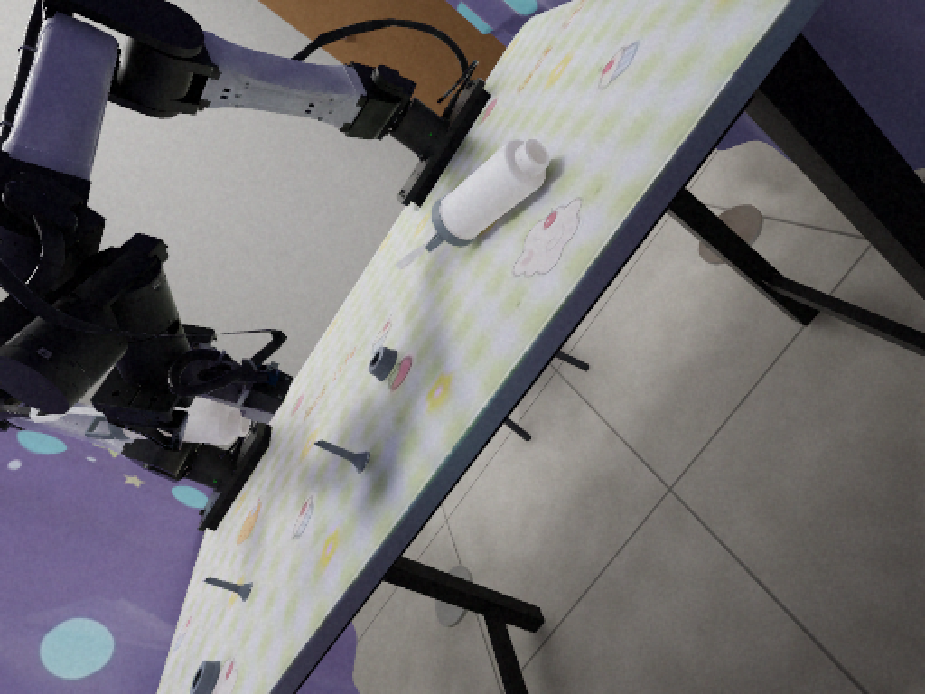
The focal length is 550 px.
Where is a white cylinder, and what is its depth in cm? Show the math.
Position in the image: (465, 225)
Opposite edges: (455, 188), (487, 227)
Span in pixels = √((487 - 455)² + (227 - 188)²) = 50 px
True span ≈ 4.4 cm
Distance = focal length · true span / span in pixels = 550 · 4.4 / 50 = 48.4 cm
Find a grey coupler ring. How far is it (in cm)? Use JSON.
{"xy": [382, 365], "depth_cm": 54.7}
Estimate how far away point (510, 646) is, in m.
1.100
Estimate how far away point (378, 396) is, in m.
0.545
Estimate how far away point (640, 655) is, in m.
1.005
